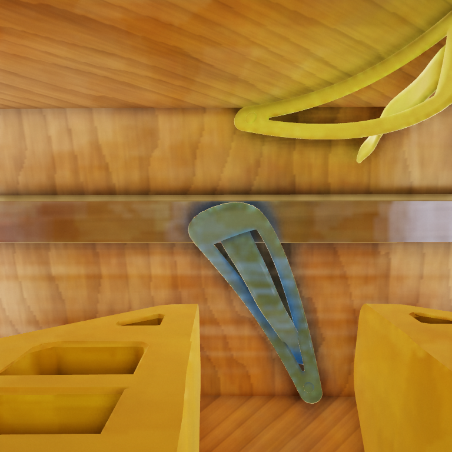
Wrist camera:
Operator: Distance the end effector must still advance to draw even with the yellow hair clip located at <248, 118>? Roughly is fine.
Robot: Approximately 3 centimeters.
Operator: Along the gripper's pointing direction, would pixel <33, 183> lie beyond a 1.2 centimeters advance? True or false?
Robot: True.
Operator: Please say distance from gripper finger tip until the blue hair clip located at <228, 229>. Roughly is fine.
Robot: Approximately 2 centimeters.
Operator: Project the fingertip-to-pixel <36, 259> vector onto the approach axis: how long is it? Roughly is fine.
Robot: Approximately 3 centimeters.
